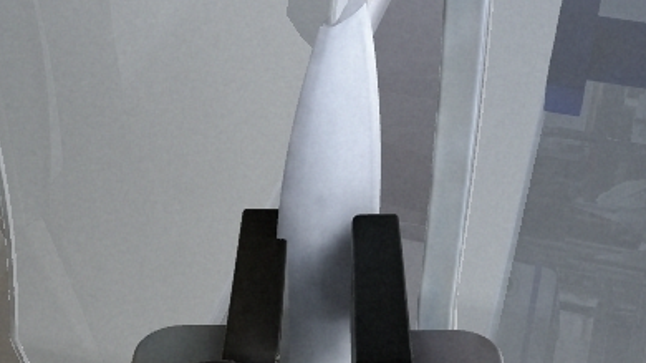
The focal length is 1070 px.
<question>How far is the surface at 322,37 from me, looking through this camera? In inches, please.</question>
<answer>5.3 in.</answer>
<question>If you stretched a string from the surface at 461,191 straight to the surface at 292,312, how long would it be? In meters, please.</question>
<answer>0.052 m.</answer>
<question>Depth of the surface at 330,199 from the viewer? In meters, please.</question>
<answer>0.154 m.</answer>
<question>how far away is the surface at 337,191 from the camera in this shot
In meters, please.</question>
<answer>0.154 m.</answer>
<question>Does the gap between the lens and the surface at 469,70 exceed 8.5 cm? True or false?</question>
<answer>True.</answer>
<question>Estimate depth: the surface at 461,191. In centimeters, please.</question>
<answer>20.1 cm.</answer>
